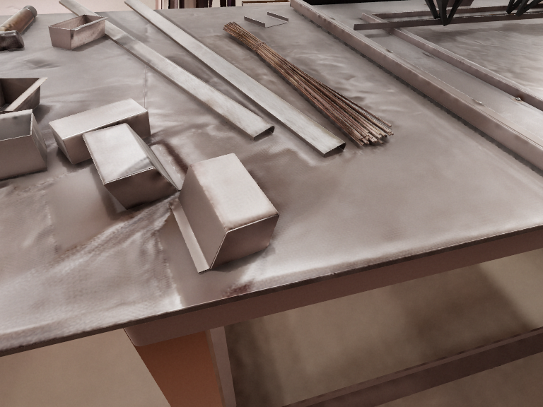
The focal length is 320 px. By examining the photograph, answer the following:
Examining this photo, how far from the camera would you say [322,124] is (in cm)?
45.5

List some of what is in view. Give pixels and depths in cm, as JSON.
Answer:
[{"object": "long silver metal strip", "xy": [512, 18], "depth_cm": 81.4}, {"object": "small metal box", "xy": [142, 181], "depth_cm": 30.8}, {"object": "long metal bar", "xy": [253, 123], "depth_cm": 43.1}, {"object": "hammer", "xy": [13, 40], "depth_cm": 61.2}]

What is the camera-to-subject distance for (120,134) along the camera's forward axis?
0.345 metres

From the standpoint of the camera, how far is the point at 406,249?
11.60 inches

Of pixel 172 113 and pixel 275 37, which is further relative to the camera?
pixel 275 37

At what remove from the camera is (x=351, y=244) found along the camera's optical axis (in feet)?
0.975

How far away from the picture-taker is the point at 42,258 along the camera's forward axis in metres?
0.273

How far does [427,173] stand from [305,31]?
0.551 meters

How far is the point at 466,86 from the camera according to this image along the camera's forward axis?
1.798ft

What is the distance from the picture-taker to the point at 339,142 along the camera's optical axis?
1.314ft

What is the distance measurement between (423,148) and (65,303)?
0.420 metres

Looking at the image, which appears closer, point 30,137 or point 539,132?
point 30,137

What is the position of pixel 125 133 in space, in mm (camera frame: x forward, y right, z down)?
(347, -158, -75)

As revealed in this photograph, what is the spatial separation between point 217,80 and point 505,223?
0.456 metres

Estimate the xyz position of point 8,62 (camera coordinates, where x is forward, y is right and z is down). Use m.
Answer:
(0.582, -0.482, -0.258)

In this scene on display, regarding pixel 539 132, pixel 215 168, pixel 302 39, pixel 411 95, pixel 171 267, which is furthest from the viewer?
pixel 302 39

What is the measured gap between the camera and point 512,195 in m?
0.355

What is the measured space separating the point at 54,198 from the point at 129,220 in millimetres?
89
